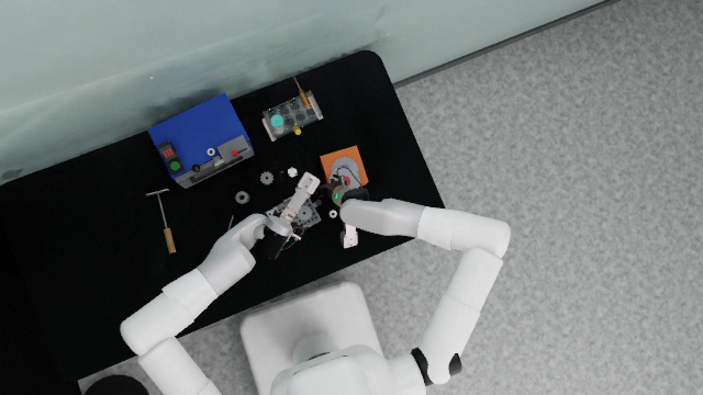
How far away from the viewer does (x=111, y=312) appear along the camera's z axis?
1684mm

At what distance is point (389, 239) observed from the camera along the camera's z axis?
178.2cm

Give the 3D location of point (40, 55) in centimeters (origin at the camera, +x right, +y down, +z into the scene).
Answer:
(-57.6, -26.3, 109.9)

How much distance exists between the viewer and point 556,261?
8.483 ft

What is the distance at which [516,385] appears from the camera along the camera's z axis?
250.6cm

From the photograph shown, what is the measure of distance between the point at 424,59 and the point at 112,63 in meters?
1.39

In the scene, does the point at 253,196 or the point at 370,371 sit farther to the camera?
the point at 253,196

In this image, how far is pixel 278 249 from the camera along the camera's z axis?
4.285ft

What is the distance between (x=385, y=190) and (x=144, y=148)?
2.372 feet

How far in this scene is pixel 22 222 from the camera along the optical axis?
5.545ft

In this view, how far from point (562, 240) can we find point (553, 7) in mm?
987

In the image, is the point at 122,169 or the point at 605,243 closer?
the point at 122,169

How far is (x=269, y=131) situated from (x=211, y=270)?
65.6 centimetres

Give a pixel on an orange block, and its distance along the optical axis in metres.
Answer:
(334,156), 1.737 metres

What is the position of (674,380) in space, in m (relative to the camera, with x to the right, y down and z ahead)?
(1.402, 0.793, 2.572)

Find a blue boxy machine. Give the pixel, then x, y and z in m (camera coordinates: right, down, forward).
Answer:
[213,125], at (-0.373, -0.195, 1.607)

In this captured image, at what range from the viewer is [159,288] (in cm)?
170.4

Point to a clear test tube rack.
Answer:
[299,110]

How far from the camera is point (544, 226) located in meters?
2.60

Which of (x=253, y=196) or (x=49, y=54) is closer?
(x=49, y=54)
